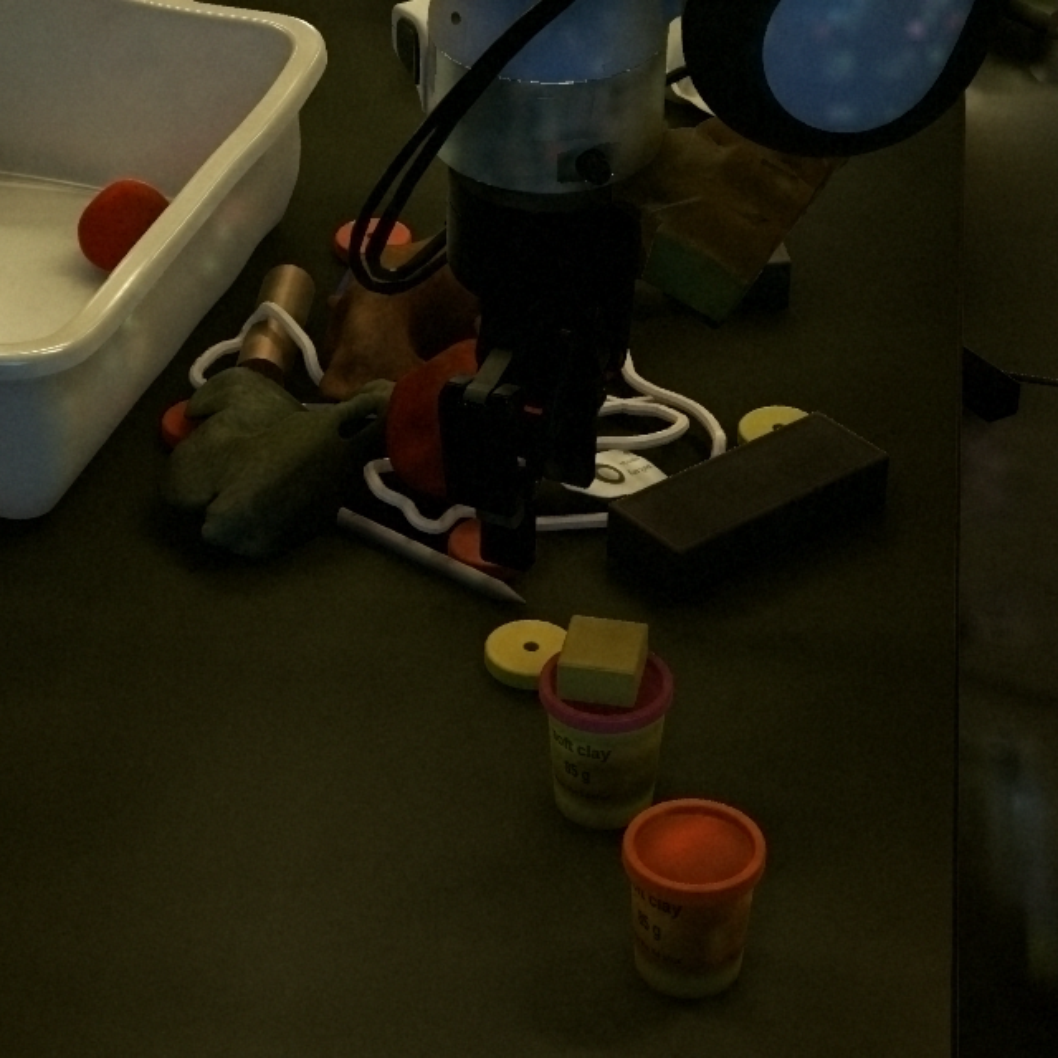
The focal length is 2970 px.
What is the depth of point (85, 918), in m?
1.112
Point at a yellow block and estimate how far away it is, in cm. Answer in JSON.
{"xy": [592, 655], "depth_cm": 112.4}
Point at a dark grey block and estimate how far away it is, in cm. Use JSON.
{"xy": [667, 526], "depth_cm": 128.1}
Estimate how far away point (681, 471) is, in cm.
131.6
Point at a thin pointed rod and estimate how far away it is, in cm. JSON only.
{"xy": [395, 541], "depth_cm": 130.5}
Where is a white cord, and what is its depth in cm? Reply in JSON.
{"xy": [635, 407], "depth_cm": 139.5}
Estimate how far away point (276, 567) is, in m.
1.301
